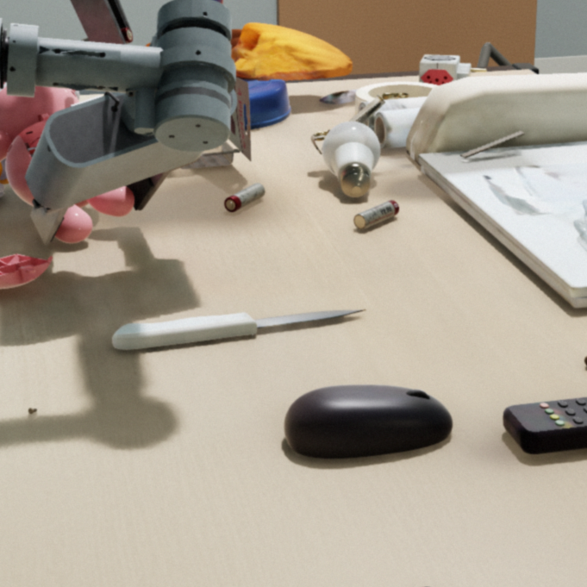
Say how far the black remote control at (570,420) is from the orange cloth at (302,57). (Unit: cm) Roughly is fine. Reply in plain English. Estimated: 84 centimetres.
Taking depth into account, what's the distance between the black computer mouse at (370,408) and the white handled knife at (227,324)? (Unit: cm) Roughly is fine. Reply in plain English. Just about 20 centimetres.
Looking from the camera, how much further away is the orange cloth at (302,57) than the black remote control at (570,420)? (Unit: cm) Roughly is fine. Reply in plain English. It's 75 centimetres farther away.
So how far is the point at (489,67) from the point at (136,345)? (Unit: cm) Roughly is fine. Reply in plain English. Around 93 centimetres, point to point.
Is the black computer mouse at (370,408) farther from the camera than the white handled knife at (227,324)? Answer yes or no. No
